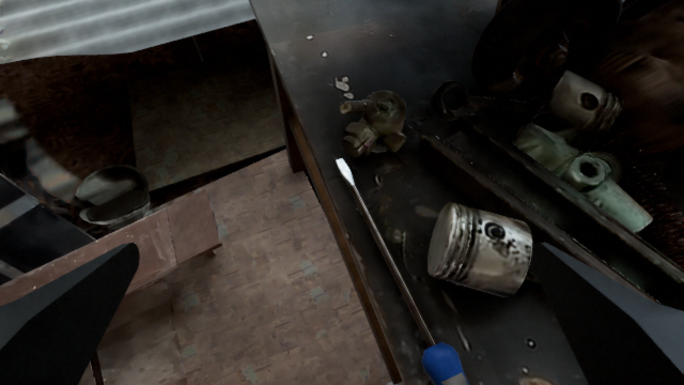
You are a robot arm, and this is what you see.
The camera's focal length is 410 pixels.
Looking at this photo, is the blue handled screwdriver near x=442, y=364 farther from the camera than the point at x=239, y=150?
No.
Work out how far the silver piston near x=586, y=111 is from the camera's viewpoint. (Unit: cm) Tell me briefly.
Depth: 29.5 cm.
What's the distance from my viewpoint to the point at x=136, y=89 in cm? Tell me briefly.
Roughly 127.7 cm from the viewpoint.
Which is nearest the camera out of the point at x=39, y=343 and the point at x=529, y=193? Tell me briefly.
The point at x=39, y=343 is nearer the lens.
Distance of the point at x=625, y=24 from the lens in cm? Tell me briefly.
Approximately 31.3 cm.
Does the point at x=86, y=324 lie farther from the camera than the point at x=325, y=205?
No.
